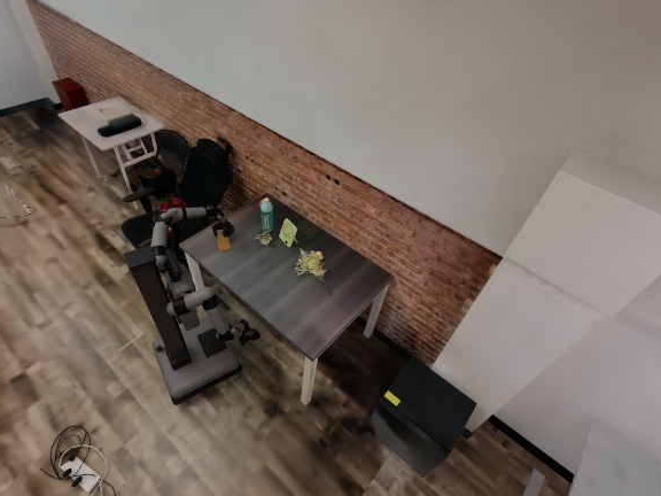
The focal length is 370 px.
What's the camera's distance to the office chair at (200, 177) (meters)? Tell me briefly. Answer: Somewhere near 3.06 m.
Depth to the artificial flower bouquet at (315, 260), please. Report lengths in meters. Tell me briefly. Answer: 2.36 m or so.
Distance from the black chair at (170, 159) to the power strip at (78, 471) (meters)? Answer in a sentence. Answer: I'd say 2.52 m.
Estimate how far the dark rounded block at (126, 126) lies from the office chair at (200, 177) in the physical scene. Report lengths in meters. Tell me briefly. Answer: approx 0.96 m
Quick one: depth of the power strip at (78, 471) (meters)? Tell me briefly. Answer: Estimated at 2.15 m.
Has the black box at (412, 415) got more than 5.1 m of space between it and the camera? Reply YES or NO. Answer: NO.
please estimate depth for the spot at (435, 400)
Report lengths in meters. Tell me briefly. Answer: About 2.19 m.
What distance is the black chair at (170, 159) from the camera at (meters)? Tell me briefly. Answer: Roughly 3.45 m.
